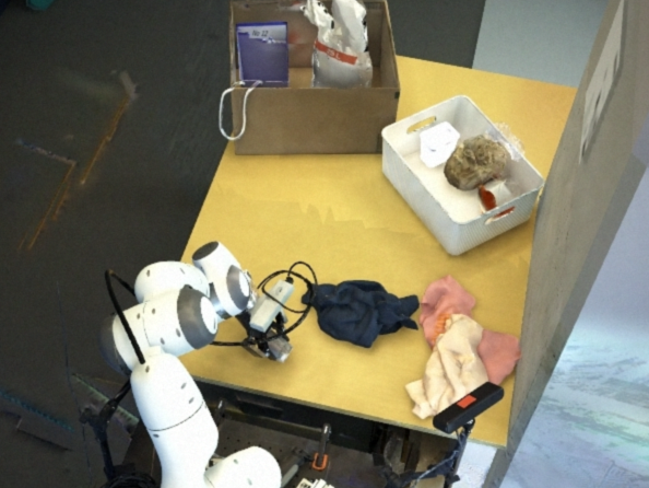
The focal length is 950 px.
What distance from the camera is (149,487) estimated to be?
2.15 meters

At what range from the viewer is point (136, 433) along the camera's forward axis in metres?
2.22

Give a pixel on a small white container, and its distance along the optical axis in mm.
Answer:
(433, 155), 2672 mm

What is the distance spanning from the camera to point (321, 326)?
2.38 metres

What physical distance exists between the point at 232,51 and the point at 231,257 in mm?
754

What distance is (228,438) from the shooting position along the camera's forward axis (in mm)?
2212

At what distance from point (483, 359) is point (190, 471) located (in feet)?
3.10

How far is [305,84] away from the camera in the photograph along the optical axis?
2.91 m

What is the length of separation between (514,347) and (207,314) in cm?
98.8

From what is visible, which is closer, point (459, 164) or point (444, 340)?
point (444, 340)

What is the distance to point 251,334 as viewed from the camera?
2216 mm

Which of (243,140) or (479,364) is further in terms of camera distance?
(243,140)

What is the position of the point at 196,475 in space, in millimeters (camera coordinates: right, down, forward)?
(-222, 400, 1634)

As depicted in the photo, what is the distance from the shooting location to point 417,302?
8.027 feet

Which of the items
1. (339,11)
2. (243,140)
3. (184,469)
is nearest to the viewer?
(184,469)

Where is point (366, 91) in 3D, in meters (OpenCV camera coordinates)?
(0.113, -0.410, 2.548)

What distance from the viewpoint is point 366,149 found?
8.968 ft

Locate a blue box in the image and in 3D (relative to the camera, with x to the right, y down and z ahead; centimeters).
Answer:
[261,61], at (-18.5, -53.5, 278.1)

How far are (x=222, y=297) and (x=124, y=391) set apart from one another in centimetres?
30.2
